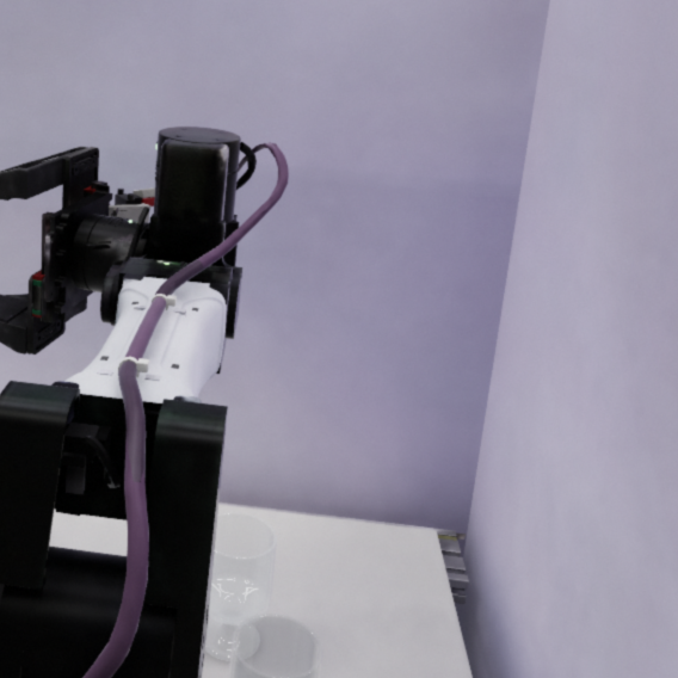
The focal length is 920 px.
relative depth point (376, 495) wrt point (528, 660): 9 inches
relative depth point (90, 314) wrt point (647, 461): 14 inches
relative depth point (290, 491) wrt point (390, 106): 7 inches
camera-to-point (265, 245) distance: 38 inches
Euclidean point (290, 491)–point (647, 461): 21 inches
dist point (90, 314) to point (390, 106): 16 inches
